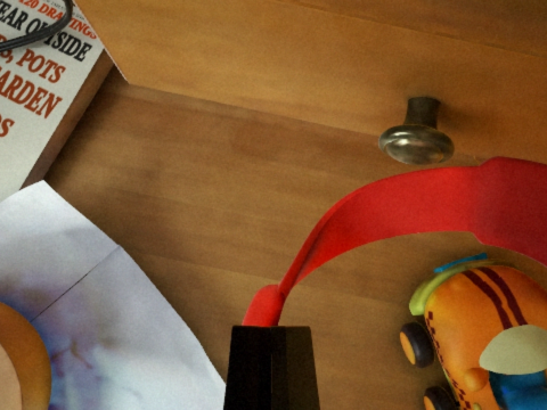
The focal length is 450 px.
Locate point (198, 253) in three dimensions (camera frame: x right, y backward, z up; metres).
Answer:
(-0.052, -0.313, -0.034)

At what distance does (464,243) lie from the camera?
0.32 metres

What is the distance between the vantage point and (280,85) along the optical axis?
0.467 ft

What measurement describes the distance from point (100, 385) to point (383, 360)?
18.7 cm

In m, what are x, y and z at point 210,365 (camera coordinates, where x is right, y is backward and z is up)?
(-0.040, -0.281, -0.100)

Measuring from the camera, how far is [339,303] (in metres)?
0.31

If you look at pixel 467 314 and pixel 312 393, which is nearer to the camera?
pixel 312 393

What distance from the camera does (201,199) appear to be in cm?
31.8

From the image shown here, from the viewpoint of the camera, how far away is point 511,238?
9.9cm

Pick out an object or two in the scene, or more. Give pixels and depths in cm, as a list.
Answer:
- orange toy car [516, 321]: 25.7 cm

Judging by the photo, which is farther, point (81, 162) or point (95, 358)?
point (81, 162)

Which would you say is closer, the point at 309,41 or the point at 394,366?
the point at 309,41

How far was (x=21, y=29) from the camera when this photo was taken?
307 mm

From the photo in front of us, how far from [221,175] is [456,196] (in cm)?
23.3

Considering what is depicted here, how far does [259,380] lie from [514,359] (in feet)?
0.75

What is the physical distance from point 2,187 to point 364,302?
0.25 metres

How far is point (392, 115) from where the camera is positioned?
0.484ft

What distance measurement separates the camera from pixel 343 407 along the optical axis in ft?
0.99
